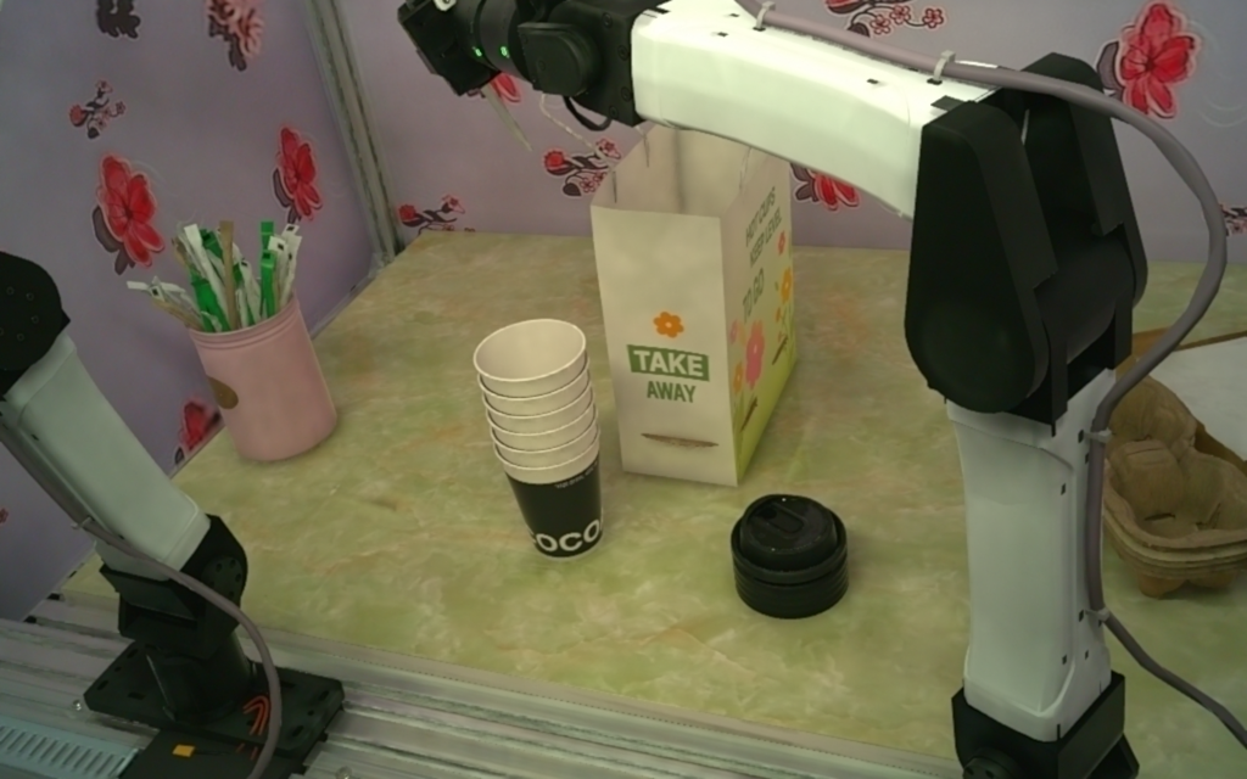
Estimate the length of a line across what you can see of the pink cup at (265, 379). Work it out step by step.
Physical size: about 10.4 cm
Opposite edges: (214, 398), (317, 362)
Apparent size = sqrt((317 - 214)^2 + (398 - 362)^2) = 109 px
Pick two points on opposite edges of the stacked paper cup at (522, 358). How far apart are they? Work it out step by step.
Physical size: about 8.6 cm
Opposite edges: (474, 358), (584, 358)
Apparent size = 584 - 474 = 110 px
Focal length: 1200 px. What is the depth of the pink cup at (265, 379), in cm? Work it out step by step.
Distance from the camera = focal length * physical size / apparent size = 1200 * 10.4 / 109 = 114.5 cm
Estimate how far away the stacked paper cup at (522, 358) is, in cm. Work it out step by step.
Distance from the camera = focal length * physical size / apparent size = 1200 * 8.6 / 110 = 93.8 cm
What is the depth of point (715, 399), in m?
1.01
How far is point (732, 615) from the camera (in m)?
0.93
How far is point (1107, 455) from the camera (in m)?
0.98
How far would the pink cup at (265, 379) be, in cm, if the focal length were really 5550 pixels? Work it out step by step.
Distance from the camera = focal length * physical size / apparent size = 5550 * 10.4 / 109 = 529.5 cm
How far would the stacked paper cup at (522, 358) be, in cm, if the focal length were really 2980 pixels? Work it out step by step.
Distance from the camera = focal length * physical size / apparent size = 2980 * 8.6 / 110 = 233.0 cm
